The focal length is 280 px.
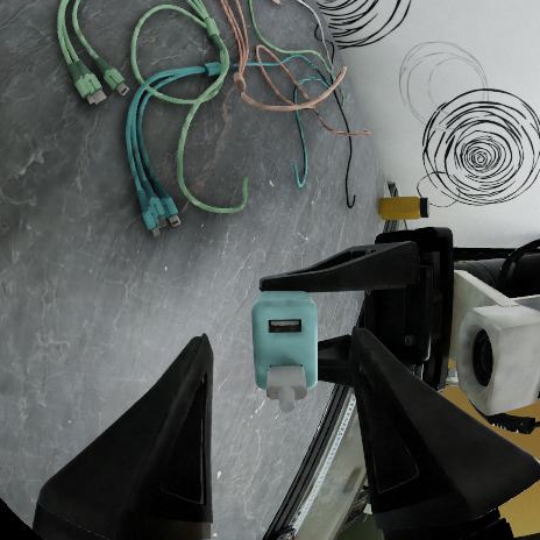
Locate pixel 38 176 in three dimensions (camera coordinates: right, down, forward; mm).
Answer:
(-139, -48, 116)

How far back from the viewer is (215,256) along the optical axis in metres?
0.23

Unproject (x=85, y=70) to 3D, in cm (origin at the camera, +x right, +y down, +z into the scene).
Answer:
(-12.3, -11.9, 11.4)

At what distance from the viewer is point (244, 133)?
0.24 meters

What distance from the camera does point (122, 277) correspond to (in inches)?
6.67

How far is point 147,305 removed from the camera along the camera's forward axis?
18.5cm

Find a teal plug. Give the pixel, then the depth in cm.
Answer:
[275,353], 10.8 cm

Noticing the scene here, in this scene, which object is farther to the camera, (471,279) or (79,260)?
(79,260)

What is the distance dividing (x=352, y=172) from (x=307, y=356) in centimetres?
39.6

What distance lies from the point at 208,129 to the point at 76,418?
0.25 m

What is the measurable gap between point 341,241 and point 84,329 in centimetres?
35.8

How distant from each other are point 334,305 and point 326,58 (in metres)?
0.40

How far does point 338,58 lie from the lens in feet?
1.22

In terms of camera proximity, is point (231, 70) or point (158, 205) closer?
point (158, 205)

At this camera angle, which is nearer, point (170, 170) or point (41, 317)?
point (41, 317)

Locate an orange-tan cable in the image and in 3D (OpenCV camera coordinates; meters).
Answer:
(241, 66), at (-0.032, -0.190, 0.210)

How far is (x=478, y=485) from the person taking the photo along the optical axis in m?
0.03

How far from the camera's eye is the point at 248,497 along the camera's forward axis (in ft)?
0.92

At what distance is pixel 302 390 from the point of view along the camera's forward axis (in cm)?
8.9
